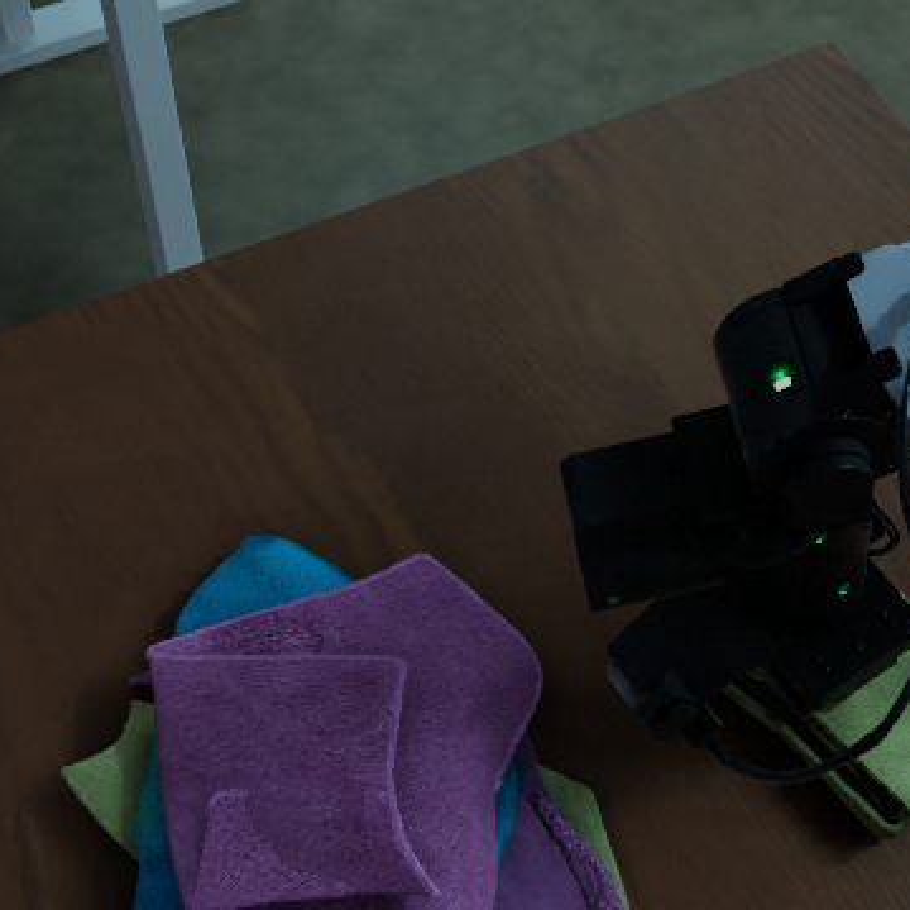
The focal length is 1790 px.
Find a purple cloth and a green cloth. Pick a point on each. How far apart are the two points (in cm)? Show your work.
Purple cloth: at (332, 736), depth: about 84.2 cm
Green cloth: at (109, 802), depth: about 87.2 cm
Difference in the image plane: about 11.9 cm
Depth difference = 87.2 - 84.2 = 3.0 cm
Distance = sqrt(difference in the image plane^2 + depth difference^2) = sqrt(11.9^2 + 3.0^2) = 12.3 cm
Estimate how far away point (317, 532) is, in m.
1.01
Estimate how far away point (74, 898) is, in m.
0.88
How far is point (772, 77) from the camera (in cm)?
125.7
